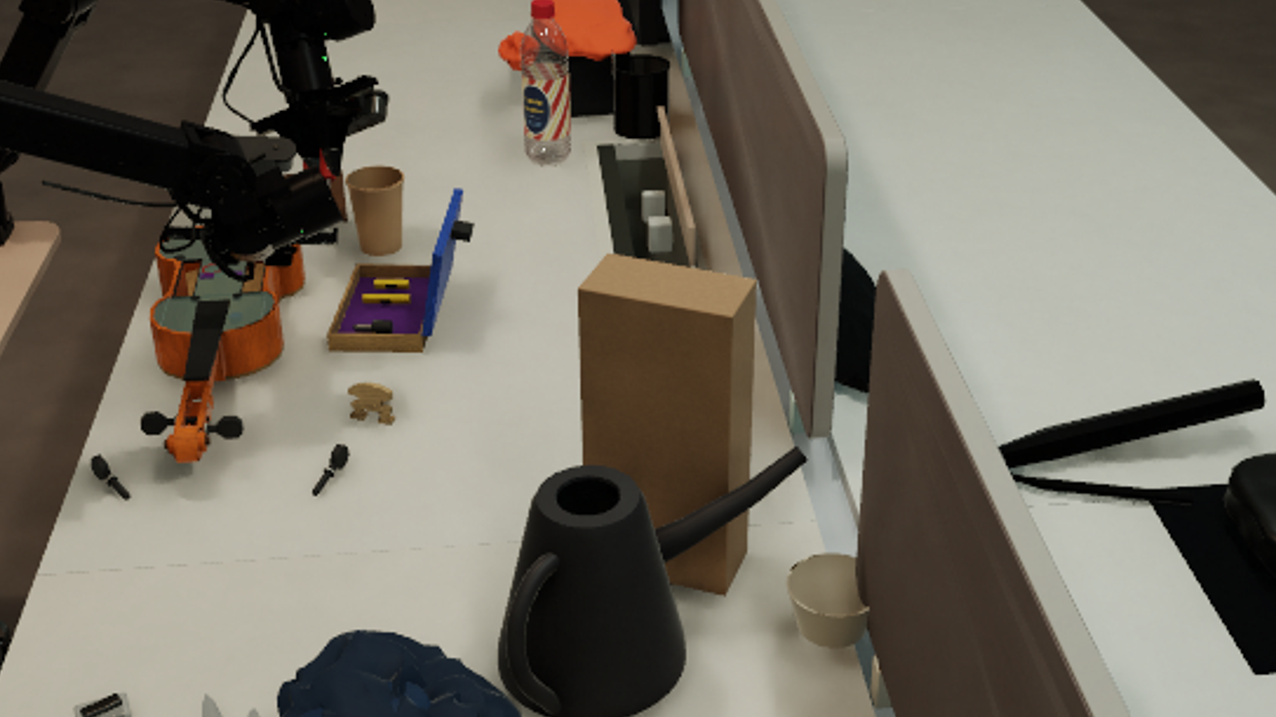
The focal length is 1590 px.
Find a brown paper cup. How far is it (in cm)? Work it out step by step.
Location: (377, 191)
Opposite edges: (374, 167), (374, 256)
Size in the image = 256 - 167 = 89 px
Actual size ≈ 11.1 cm
Depth = focal length × actual size / size in the image = 1590 × 11.1 / 89 = 198.3 cm
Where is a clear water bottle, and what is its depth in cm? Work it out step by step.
Location: (544, 135)
Opposite edges: (546, 18), (546, 163)
Size in the image = 163 - 18 = 145 px
Actual size ≈ 20.2 cm
Depth = focal length × actual size / size in the image = 1590 × 20.2 / 145 = 221.5 cm
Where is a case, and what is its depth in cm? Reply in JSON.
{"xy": [424, 280], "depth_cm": 189.8}
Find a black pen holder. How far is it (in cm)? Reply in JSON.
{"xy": [640, 104], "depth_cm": 225.7}
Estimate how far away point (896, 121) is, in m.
2.369
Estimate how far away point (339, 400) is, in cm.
168.0
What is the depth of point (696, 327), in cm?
129.3
